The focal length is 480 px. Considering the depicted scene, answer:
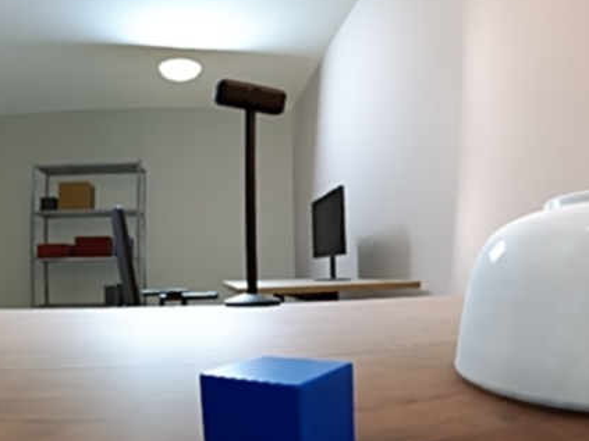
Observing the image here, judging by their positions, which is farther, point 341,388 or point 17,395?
point 17,395

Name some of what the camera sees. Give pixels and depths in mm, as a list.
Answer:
- blue cube [284,411]: 65 mm

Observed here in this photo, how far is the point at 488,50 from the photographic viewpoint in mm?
1453

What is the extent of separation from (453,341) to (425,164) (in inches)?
71.57

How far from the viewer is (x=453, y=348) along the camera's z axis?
19.2 cm

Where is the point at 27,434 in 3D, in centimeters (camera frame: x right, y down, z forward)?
(-6.1, 4.7, 8.9)

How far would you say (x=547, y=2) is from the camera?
113.1 cm

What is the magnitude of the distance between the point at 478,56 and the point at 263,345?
5.175 ft

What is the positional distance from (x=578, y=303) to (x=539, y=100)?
1.330m

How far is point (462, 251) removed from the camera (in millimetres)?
1642

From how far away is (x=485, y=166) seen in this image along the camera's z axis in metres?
1.500

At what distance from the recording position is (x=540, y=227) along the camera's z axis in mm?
115

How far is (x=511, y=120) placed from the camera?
53.01 inches

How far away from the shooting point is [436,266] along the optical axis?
184.1cm

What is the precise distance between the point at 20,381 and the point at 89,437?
2.70 inches

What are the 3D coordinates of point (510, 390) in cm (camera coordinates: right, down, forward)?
(5.4, 4.2, 10.6)
